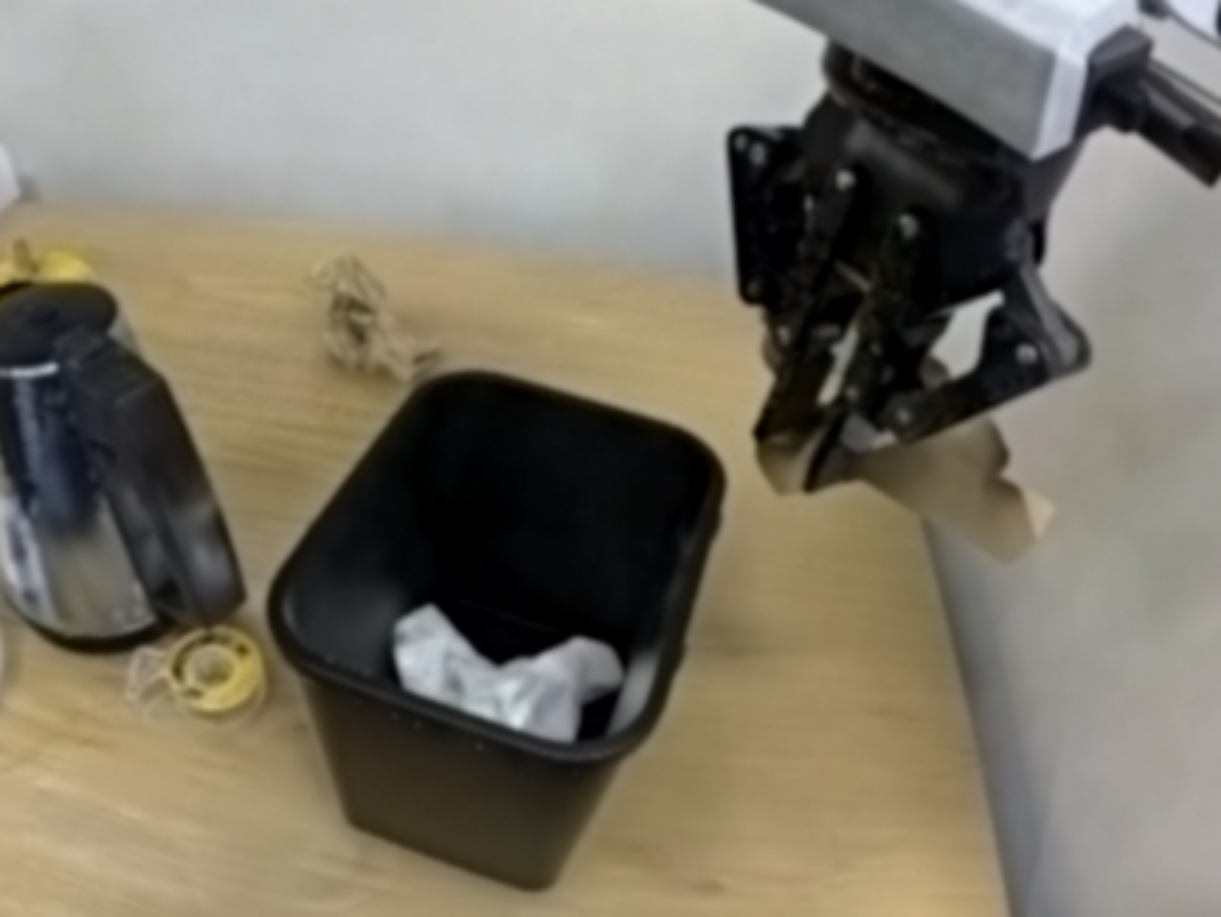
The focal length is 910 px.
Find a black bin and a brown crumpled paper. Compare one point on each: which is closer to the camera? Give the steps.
Black bin: pixel (426, 521), depth ~ 45.9 cm
Brown crumpled paper: pixel (367, 327), depth ~ 65.8 cm
Comparison: 45.9 < 65.8
Closer: black bin
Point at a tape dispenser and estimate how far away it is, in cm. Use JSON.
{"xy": [237, 693], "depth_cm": 43.4}
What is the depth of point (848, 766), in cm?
48.4
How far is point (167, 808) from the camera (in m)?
0.397
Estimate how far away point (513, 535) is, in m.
0.487
